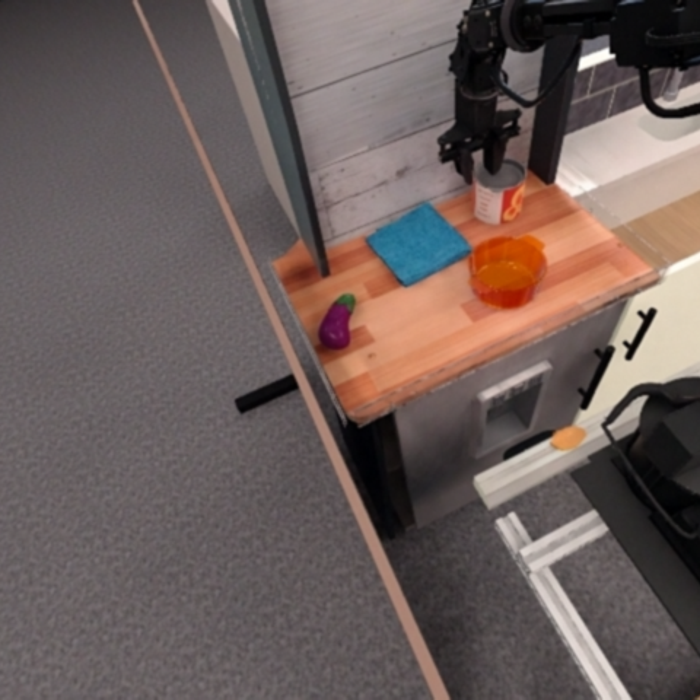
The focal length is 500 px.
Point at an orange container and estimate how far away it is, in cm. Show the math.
Pixel: (505, 266)
Endpoints: (469, 271), (546, 271)
Size in pixels = 546 - 469 = 77 px
Physical size ≈ 8.9 cm
Depth = focal length × physical size / size in pixels = 500 × 8.9 / 77 = 57.8 cm
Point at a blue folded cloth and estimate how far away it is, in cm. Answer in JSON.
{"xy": [433, 238], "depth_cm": 64.9}
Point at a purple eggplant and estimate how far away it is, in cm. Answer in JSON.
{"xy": [339, 333], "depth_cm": 56.0}
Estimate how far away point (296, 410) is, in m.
1.230
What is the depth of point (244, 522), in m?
1.086
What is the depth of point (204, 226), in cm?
166.4
